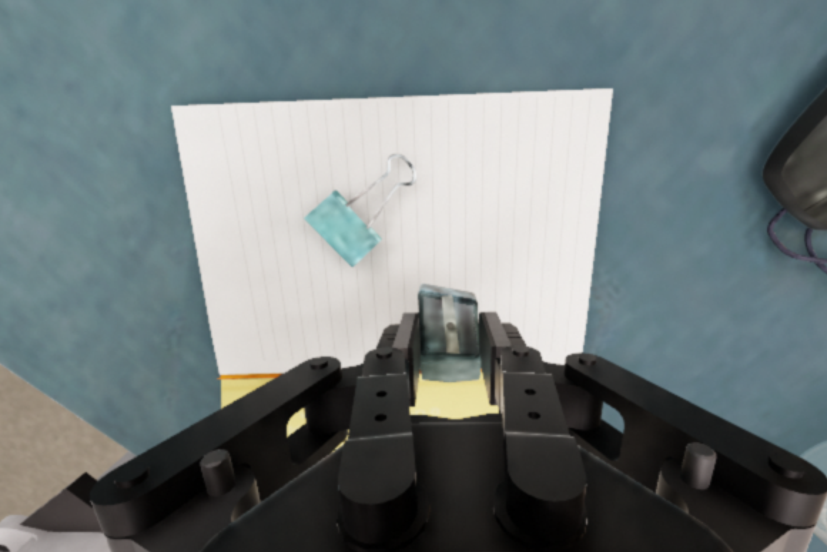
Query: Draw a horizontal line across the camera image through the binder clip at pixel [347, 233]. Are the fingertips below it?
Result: yes
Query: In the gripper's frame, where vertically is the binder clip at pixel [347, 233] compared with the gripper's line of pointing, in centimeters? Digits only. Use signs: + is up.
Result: 3.8
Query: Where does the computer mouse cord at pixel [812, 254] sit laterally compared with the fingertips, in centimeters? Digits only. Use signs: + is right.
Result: 19.0
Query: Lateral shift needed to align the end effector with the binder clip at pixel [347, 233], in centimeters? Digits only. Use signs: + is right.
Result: -4.9
